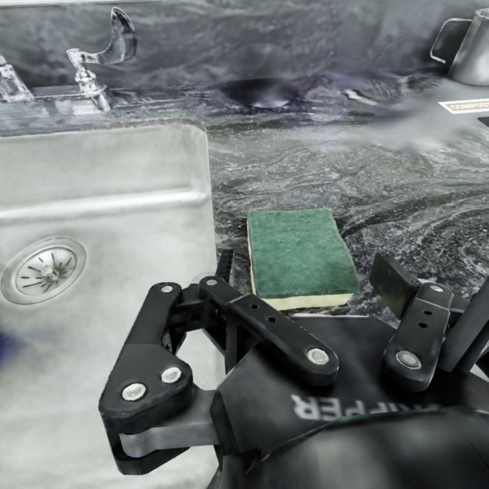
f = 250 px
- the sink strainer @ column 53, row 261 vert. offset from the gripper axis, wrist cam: 4.5 in down
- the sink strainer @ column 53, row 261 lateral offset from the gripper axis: 13.9 in to the left
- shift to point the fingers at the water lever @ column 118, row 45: 7.6 in to the left, then 6.7 in up
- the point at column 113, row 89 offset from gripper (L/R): 10.4 in to the left
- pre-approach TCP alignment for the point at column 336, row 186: 2.1 in to the right, then 1.0 in up
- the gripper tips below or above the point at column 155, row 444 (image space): above
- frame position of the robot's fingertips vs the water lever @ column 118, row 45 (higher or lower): lower
